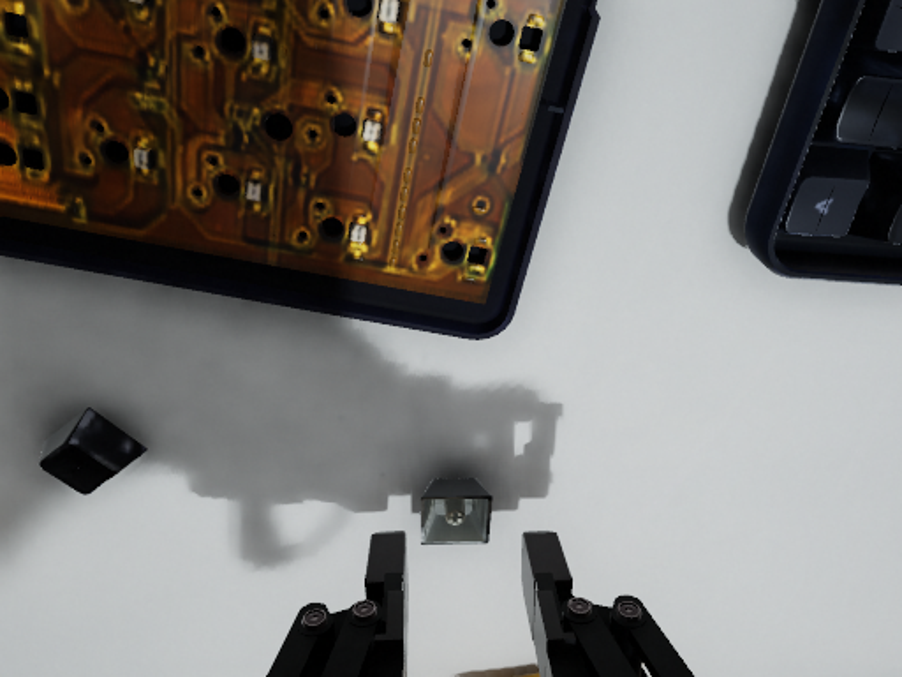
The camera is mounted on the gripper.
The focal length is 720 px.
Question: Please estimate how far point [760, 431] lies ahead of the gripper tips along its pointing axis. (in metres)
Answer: 0.018 metres

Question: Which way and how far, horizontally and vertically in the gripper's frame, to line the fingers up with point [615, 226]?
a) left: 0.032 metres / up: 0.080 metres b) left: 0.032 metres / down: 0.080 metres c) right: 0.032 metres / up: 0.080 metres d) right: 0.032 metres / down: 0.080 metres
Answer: c)

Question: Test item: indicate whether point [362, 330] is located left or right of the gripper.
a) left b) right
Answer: a)

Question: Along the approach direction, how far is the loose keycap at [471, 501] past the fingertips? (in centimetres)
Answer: 2.0 centimetres

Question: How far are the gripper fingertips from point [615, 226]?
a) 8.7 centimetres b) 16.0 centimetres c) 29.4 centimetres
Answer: a)

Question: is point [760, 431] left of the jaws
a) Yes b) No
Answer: b)

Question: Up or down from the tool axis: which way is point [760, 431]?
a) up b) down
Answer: a)

